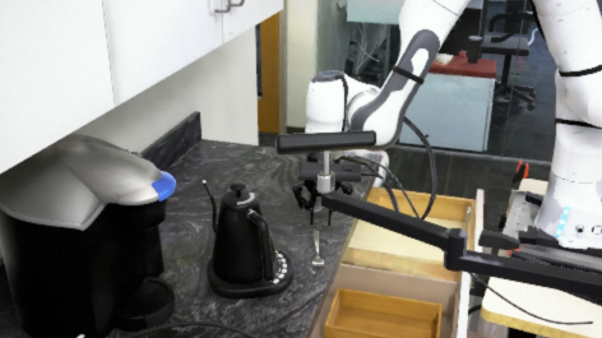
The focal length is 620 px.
Which is the more faraway one, the black gooseneck kettle at column 236, row 255 or the point at column 23, row 61? black gooseneck kettle at column 236, row 255
Is the point at column 240, row 160 nearer to the camera than the point at column 3, row 277, or the other way round? point at column 3, row 277
Give the depth of the point at column 227, row 152 relative to the camera. In m, please. Just the number. 2.01
Figure out whether the point at column 398, row 259 or the point at column 500, row 281 is nearer the camera. point at column 500, row 281
So how far away from us is the point at column 96, row 89 in this picture (m)? Just the number. 0.97
Using depth, how far is the point at column 227, row 152 from the black gooseneck kettle at column 236, row 255 (m)? Just the number. 0.78
